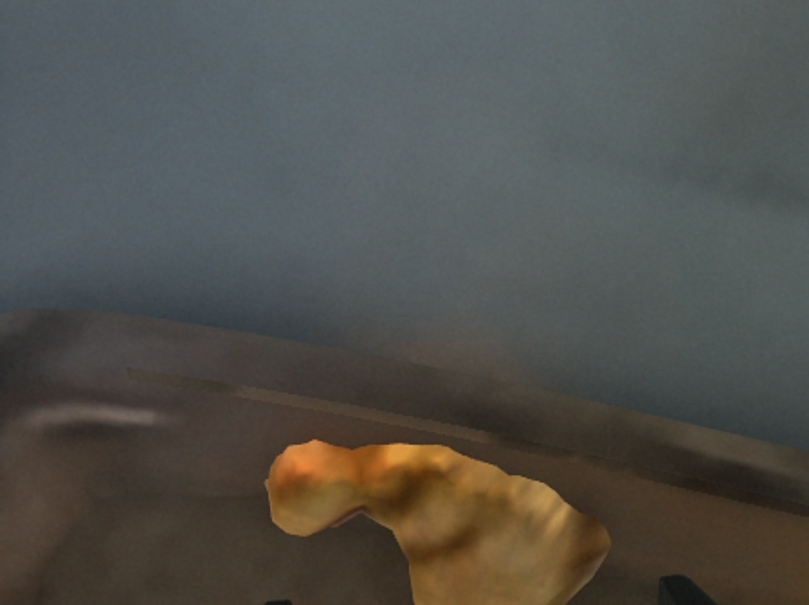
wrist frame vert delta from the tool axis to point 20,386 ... 0.7 inches up.
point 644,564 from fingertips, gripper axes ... 1.0 inches right; 0.5 inches down; 0.9 inches forward.
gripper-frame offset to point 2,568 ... 2.7 inches left; 0.5 inches down; 1.0 inches forward.
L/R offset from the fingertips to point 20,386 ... 2.3 inches left.
